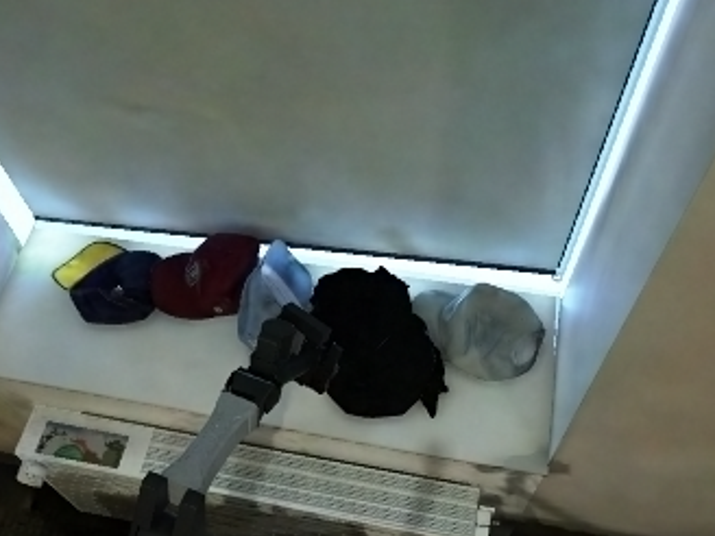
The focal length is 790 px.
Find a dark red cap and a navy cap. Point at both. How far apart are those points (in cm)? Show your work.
Dark red cap: at (205, 284), depth ~ 166.5 cm
Navy cap: at (110, 282), depth ~ 176.4 cm
Offset across the image ~ 23.2 cm
Depth offset = 176.4 - 166.5 = 9.9 cm
Distance = sqrt(offset across the image**2 + depth offset**2) = sqrt(23.2**2 + 9.9**2) = 25.2 cm
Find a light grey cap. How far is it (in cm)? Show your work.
Location: (476, 347)
Edges: (461, 370), (490, 283)
Size in pixels = sqrt((490 - 461)**2 + (370 - 283)**2) = 92 px
True size ~ 18.9 cm
Distance from the camera = focal length * true size / size in pixels = 790 * 18.9 / 92 = 162.3 cm
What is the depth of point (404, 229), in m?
1.640
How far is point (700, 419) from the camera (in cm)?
120.1
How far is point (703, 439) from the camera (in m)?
1.259
